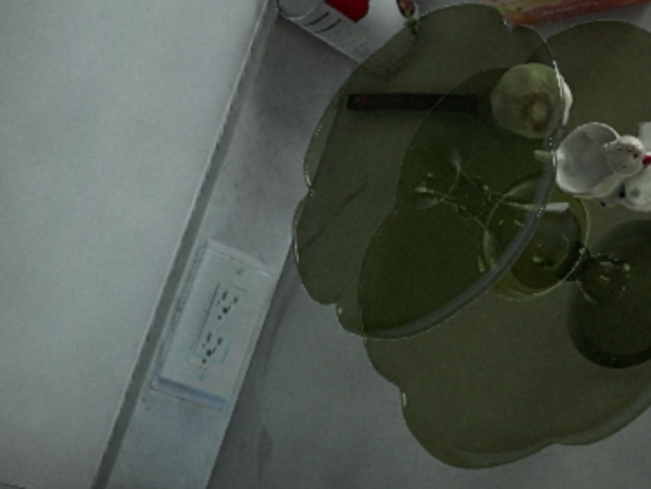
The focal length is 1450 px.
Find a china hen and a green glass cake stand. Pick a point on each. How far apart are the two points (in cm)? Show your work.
China hen: pixel (601, 175), depth ~ 93.8 cm
Green glass cake stand: pixel (402, 220), depth ~ 88.6 cm
Offset in the image plane ~ 12.9 cm
Depth offset = 93.8 - 88.6 = 5.2 cm
Total distance = sqrt(offset in the image plane**2 + depth offset**2) = sqrt(12.9**2 + 5.2**2) = 13.9 cm
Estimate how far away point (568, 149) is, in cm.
94.1
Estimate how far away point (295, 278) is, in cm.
127.7
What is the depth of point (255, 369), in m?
1.27
